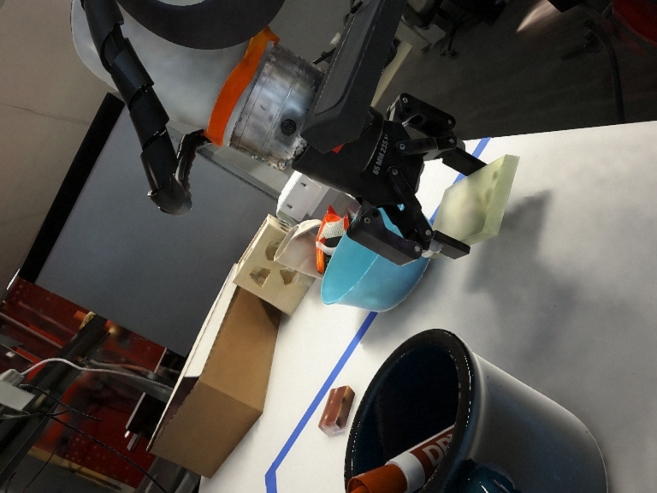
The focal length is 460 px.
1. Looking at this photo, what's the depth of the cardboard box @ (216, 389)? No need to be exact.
~75 centimetres
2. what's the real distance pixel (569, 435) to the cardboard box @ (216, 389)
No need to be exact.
~62 centimetres
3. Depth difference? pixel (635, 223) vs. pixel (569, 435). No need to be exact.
~7 centimetres
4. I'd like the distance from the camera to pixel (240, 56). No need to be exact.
~32 centimetres
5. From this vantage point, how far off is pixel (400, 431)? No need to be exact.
~28 centimetres
